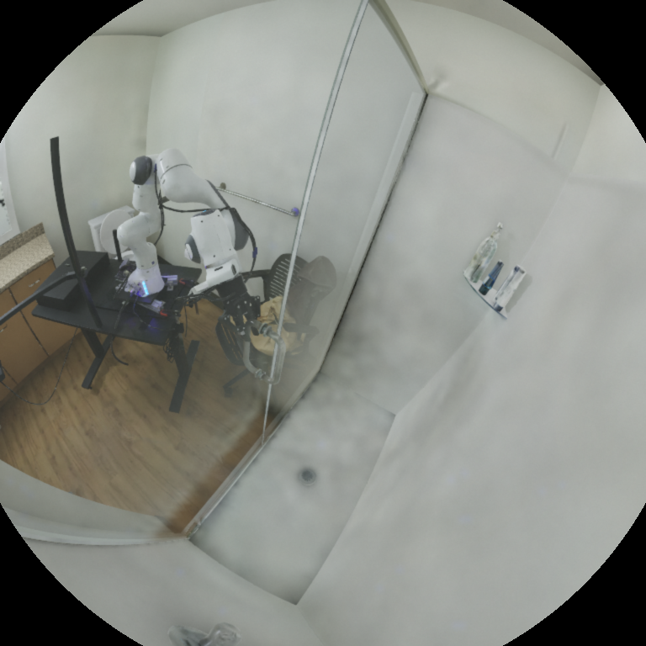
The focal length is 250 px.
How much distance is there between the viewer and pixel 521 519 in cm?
28.5

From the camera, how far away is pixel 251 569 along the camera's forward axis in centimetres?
86.9

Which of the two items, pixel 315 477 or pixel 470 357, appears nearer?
pixel 470 357

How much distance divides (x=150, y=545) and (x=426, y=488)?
101.5 cm

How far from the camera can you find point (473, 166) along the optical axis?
800mm

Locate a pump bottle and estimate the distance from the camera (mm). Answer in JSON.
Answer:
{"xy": [477, 272], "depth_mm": 963}

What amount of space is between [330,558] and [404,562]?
0.766m

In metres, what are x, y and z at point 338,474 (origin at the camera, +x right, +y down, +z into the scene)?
(0.099, 0.964, 1.420)

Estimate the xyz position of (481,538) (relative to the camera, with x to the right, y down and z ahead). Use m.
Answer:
(0.353, 0.481, 0.342)

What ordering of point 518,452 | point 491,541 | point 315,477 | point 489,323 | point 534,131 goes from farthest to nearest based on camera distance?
point 315,477
point 489,323
point 534,131
point 518,452
point 491,541

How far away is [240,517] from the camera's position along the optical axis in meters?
1.086

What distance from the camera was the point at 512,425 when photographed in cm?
51.4

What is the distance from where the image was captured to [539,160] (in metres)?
0.620

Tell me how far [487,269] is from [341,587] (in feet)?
5.088

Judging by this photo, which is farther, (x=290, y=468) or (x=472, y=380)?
(x=290, y=468)

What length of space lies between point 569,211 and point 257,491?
201.7cm

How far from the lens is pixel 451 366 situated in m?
1.273

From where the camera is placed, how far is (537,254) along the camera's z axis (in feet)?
2.519
